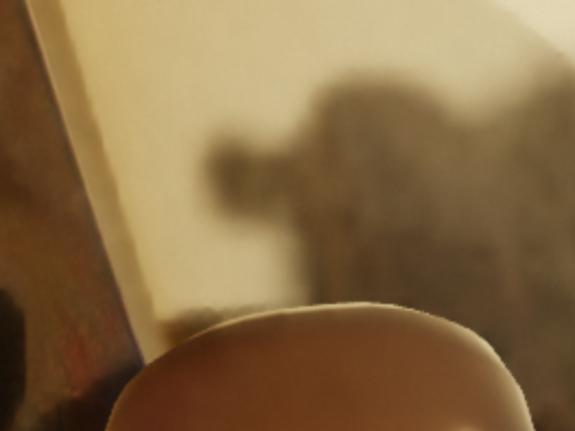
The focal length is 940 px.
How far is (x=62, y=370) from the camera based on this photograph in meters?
0.42

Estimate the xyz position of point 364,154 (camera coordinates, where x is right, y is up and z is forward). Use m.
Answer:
(0.025, 0.020, 0.301)

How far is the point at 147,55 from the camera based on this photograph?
37.3cm

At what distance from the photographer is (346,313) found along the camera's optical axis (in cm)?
9.7

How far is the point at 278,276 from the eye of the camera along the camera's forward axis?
0.38 m

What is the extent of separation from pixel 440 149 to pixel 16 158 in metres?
0.19

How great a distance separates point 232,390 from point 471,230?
0.20 metres

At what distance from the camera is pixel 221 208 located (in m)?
0.39

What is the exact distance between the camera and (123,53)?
38.7 cm

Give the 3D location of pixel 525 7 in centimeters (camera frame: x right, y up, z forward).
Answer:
(5.9, 5.1, 22.9)

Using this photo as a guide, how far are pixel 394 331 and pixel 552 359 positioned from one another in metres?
0.20

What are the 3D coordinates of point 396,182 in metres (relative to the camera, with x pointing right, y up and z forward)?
(0.035, 0.010, 0.295)

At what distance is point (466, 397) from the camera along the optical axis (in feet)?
0.30

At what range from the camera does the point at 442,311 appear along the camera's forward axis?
1.009 feet

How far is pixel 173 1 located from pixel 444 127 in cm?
12.4

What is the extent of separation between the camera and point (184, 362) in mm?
97
